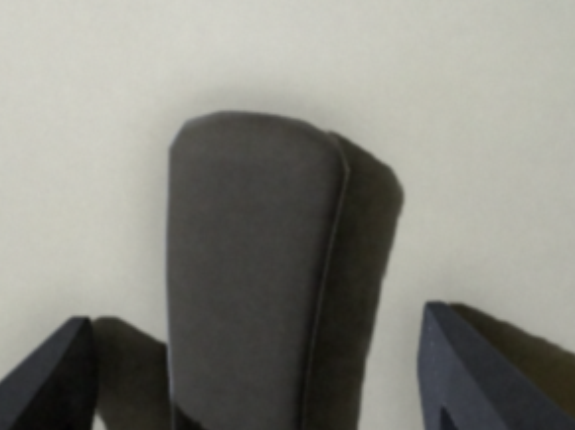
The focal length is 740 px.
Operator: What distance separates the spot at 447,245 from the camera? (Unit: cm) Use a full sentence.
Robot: The z-distance from the camera to the spot at 447,245 is 11.5 cm.
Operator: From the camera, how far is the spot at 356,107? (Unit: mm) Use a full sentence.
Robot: The range from the camera to the spot at 356,107 is 107 mm.
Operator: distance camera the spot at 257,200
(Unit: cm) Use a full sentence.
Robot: Looking through the camera, the spot at 257,200 is about 9.4 cm away.
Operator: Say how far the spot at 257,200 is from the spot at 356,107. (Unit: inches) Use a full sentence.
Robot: The vector from the spot at 257,200 to the spot at 356,107 has a length of 0.9 in.
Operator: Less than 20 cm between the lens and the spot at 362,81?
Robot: yes
